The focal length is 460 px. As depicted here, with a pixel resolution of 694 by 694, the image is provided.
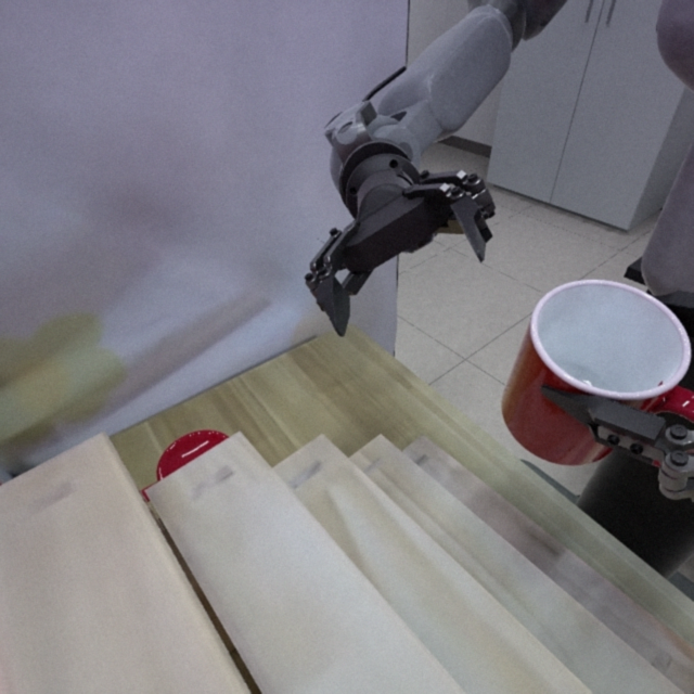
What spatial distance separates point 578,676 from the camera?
11.86 inches

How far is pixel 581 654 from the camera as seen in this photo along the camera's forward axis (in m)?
0.31

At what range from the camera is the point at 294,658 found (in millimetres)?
212

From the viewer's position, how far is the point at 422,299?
2057 millimetres

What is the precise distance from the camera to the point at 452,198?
0.937ft

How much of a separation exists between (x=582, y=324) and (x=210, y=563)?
10.45 inches

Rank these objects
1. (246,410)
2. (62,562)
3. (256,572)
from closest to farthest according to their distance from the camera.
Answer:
(62,562), (256,572), (246,410)

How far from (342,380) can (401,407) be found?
3.84 inches

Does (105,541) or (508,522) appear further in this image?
(508,522)

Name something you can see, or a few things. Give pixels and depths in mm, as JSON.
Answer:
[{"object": "red mug", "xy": [622, 334], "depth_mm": 283}]

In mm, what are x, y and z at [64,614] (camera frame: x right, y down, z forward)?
(-108, 103, 176)

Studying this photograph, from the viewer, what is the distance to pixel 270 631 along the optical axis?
221 millimetres

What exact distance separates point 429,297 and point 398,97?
1.59 m

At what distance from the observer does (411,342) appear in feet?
6.05

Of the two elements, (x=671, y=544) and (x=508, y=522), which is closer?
(x=508, y=522)

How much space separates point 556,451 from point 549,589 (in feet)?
0.42

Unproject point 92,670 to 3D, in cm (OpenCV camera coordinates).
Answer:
(-9.0, 11.4, 16.1)

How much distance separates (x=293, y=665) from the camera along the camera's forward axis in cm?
21.0
